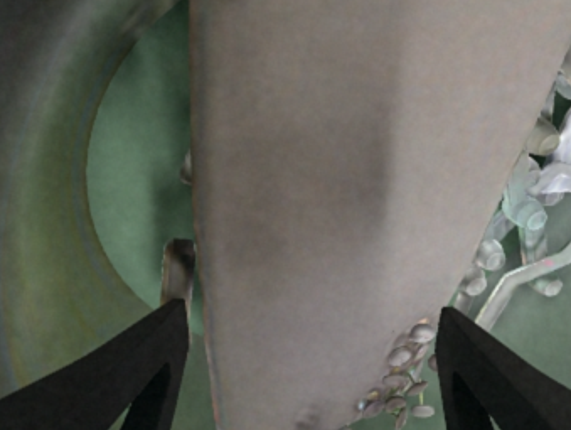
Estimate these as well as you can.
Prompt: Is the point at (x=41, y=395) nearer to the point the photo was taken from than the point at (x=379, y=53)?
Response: Yes.

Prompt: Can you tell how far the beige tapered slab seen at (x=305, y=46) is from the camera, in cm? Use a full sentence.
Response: The range from the camera to the beige tapered slab seen at (x=305, y=46) is 9.6 cm.

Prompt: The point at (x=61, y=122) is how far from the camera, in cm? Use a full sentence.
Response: The z-distance from the camera to the point at (x=61, y=122) is 14.9 cm.

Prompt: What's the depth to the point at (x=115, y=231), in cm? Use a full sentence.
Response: In this image, the depth of the point at (x=115, y=231) is roughly 19.4 cm.

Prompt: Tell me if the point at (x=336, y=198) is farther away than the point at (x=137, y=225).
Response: No.

